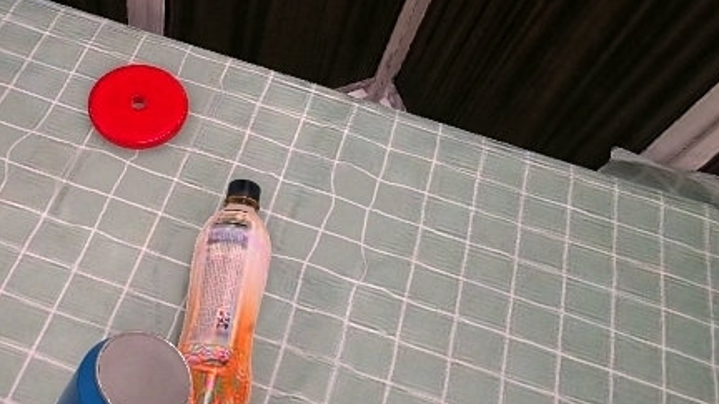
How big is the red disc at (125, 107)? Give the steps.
Actual span ~ 9.6 cm
Edges: (88, 107), (187, 107)
Span in pixels = 187 - 88 = 99 px
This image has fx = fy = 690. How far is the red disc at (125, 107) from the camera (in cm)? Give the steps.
Depth = focal length * actual span / span in pixels = 690 * 9.6 / 99 = 66.9 cm
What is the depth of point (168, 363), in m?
0.379
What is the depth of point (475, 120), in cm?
117.2
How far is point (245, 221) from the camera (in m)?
0.576
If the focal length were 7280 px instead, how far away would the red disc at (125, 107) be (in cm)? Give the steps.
Depth = focal length * actual span / span in pixels = 7280 * 9.6 / 99 = 705.9 cm
